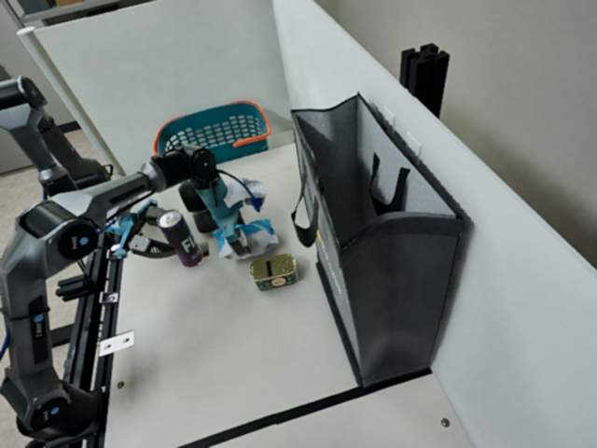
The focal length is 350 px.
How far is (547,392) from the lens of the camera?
1.079 feet

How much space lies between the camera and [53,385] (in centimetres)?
54.0

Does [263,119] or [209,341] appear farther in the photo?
[263,119]

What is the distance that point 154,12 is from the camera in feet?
3.503

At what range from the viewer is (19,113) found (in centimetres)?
69.0

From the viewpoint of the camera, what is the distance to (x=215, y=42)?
3.834 feet

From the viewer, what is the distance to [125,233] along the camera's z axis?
2.545 feet

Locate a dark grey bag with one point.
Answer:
(407, 259)

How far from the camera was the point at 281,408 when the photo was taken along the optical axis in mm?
628

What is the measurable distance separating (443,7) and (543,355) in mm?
1806

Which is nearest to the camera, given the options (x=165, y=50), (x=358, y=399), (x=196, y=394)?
(x=358, y=399)

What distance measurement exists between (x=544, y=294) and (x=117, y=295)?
0.855m

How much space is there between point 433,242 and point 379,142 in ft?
0.578

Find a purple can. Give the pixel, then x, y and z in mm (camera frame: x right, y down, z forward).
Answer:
[180, 235], at (-261, 26, 781)

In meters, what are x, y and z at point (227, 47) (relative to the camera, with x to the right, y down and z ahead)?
(-0.240, -0.595, 1.188)

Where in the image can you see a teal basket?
[166,130]

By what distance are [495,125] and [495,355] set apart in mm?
1425

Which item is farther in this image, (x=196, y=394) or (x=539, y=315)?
(x=196, y=394)

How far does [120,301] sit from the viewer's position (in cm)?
83.4

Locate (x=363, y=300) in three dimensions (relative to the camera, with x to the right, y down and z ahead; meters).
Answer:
(0.079, 0.093, 0.429)
